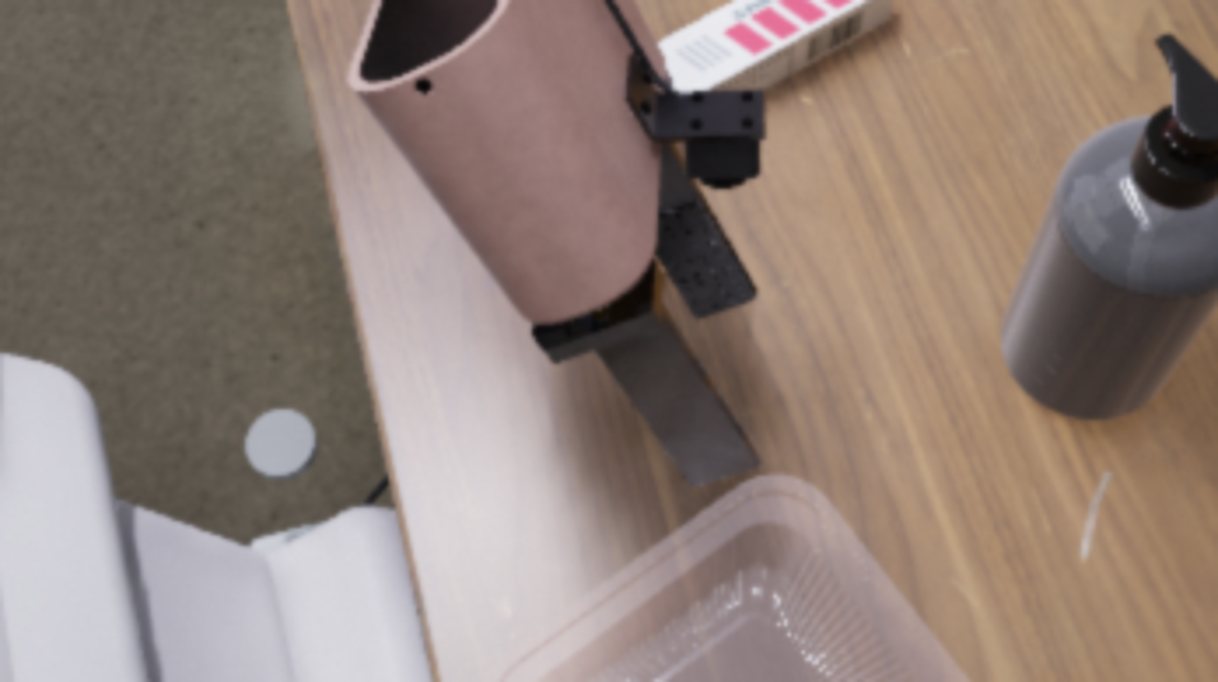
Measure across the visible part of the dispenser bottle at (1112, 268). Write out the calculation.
Real size ≈ 6.6 cm
Endpoints: (1036, 236), (1214, 311)
Size in pixels = √((1214 − 1036)² + (311 − 236)²) = 193 px
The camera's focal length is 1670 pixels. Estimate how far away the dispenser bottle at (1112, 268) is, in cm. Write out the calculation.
Depth = focal length × real size / size in pixels = 1670 × 6.6 / 193 = 57.1 cm
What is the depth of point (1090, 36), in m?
0.764
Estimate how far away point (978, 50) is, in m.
0.768
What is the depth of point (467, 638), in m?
0.681
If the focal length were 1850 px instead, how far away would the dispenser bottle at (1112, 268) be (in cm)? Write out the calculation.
Depth = focal length × real size / size in pixels = 1850 × 6.6 / 193 = 63.3 cm
